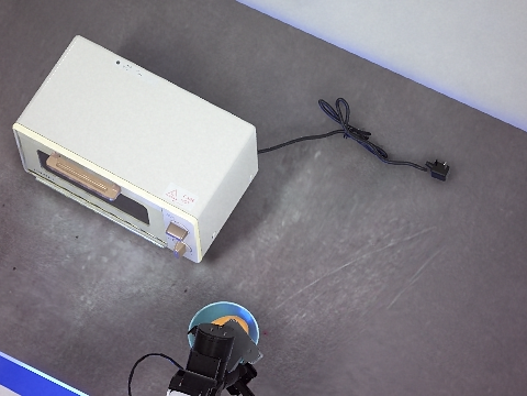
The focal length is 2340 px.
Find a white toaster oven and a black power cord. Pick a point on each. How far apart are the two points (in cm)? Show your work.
White toaster oven: pixel (137, 174), depth ≈ 390.4 cm
Black power cord: pixel (361, 138), depth ≈ 412.9 cm
Gap across the image ≈ 38.9 cm
Depth gap = 412.9 − 390.4 = 22.5 cm
Total distance = √(gap across the image² + depth gap²) = √(38.9² + 22.5²) = 44.9 cm
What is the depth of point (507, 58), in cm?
398.3
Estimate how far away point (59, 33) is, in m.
4.254
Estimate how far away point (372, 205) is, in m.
4.099
